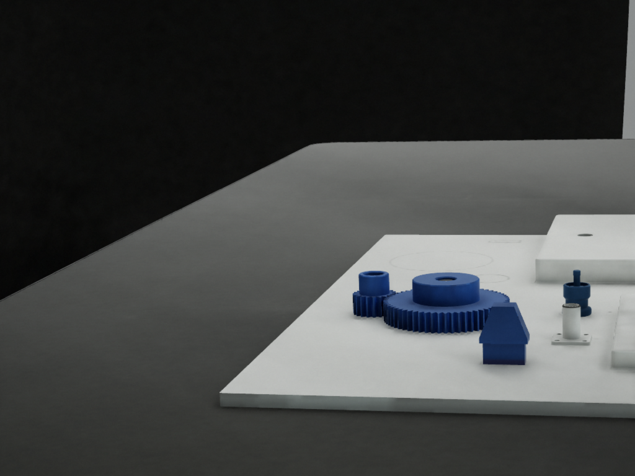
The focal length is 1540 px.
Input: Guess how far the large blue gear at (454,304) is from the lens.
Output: approximately 749 millimetres
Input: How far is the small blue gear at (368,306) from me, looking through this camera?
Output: approximately 775 millimetres
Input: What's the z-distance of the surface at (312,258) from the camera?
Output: approximately 976 millimetres
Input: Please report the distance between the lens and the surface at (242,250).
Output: approximately 1012 millimetres
